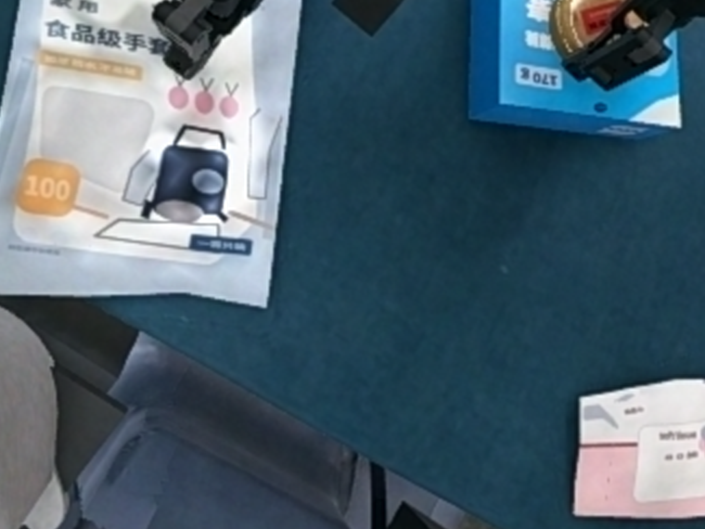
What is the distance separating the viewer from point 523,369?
507mm

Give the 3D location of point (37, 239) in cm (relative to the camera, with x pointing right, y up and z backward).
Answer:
(-17.9, 2.2, -41.9)

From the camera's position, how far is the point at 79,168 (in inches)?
16.34

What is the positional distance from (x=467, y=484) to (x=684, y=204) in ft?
0.967

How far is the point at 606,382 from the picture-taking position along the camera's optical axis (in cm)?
52.4

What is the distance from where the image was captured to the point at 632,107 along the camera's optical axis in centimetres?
46.6

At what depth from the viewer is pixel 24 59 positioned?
1.354 feet

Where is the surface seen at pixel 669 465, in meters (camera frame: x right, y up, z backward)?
(0.245, -0.146, -0.506)

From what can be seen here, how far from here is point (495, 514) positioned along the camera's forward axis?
50.3 centimetres

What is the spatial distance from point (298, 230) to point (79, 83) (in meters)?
0.166

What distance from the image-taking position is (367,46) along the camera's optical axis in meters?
0.471

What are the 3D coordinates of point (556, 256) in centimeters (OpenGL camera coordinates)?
(16.7, 1.0, -51.2)

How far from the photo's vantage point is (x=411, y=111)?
481mm

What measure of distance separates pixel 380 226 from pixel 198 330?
13.7 cm

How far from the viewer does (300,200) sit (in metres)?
0.463
